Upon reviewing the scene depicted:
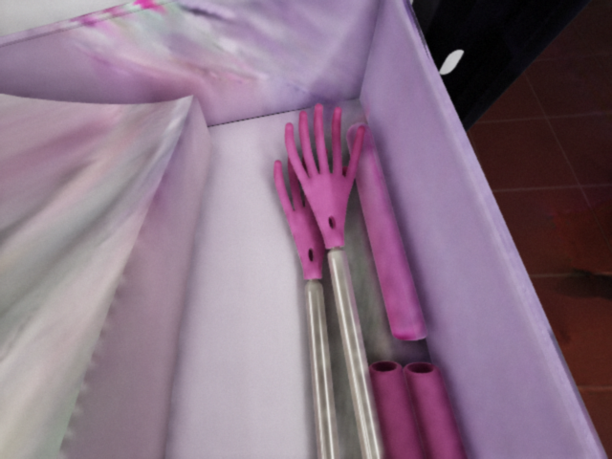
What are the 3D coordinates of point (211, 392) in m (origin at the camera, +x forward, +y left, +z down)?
(0.086, 0.040, 0.070)

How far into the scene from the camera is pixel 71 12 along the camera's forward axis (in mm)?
92

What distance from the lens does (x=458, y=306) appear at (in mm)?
64

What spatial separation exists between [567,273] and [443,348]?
122.9cm

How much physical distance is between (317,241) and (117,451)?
94 mm

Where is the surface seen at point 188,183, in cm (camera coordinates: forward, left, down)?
(9.0, 5.2, -2.1)

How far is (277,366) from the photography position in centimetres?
8.8

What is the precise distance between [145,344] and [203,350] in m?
0.026

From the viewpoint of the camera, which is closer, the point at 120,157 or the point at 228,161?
the point at 120,157

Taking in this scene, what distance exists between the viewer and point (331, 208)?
0.091 meters

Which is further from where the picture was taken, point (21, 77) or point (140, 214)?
point (21, 77)

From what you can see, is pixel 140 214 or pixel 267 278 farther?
pixel 267 278

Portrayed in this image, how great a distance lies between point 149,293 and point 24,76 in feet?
0.374

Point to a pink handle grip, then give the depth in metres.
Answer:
(389, 269), 0.084 metres

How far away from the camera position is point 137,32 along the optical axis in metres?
0.082

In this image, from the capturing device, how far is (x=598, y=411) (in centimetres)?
67.8

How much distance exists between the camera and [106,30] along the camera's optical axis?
0.261 ft

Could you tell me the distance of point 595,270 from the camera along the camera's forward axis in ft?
2.612
